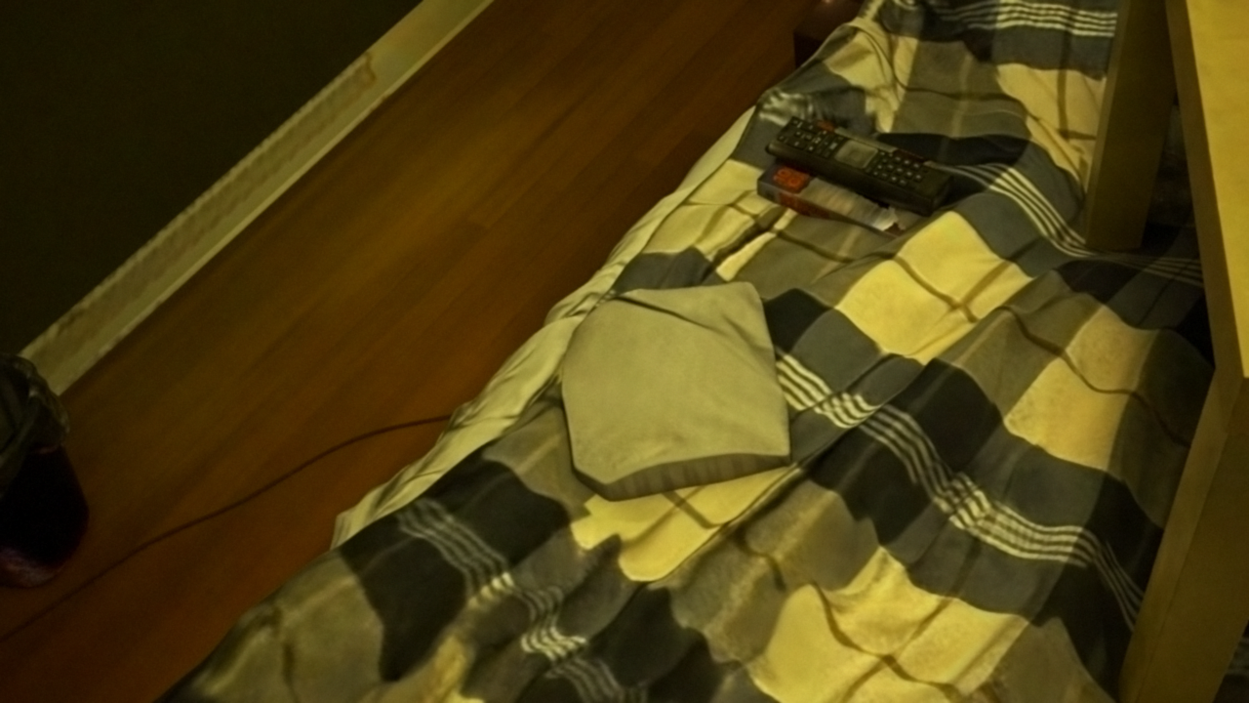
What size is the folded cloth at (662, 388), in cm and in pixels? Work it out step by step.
Real size ≈ 18.8 cm
Opposite edges: (564, 407), (776, 367)
Size in the image = √((776 - 564)² + (407 - 367)²) = 216 px
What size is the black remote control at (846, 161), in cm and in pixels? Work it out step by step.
Real size ≈ 18.1 cm
Opposite edges: (775, 135), (946, 199)
Size in the image = √((946 - 775)² + (199 - 135)²) = 183 px
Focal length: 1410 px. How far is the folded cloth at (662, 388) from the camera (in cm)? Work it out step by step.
Distance = focal length × real size / size in the image = 1410 × 18.8 / 216 = 122.7 cm
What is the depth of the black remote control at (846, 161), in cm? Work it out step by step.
Distance = focal length × real size / size in the image = 1410 × 18.1 / 183 = 139.5 cm
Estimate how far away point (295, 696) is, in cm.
108.7
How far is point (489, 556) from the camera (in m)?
1.149
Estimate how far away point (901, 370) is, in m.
1.234
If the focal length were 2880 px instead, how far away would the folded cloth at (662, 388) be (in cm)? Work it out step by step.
Distance = focal length × real size / size in the image = 2880 × 18.8 / 216 = 250.7 cm
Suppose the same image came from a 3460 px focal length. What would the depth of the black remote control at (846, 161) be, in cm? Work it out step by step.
Distance = focal length × real size / size in the image = 3460 × 18.1 / 183 = 342.2 cm
